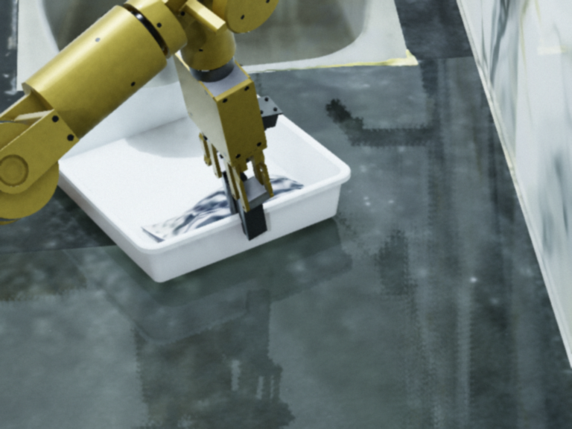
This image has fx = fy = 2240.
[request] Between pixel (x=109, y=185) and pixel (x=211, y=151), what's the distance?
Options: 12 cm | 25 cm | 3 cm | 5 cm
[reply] 25 cm
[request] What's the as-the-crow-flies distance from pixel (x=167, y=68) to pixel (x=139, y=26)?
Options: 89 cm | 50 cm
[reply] 50 cm
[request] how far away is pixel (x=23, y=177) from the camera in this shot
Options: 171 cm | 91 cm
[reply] 171 cm
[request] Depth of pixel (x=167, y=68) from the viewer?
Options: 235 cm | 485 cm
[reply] 235 cm
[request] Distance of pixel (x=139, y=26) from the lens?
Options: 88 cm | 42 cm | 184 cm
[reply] 184 cm
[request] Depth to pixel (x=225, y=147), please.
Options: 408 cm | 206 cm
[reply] 206 cm
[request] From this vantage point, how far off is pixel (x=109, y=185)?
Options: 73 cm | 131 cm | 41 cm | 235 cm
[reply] 235 cm
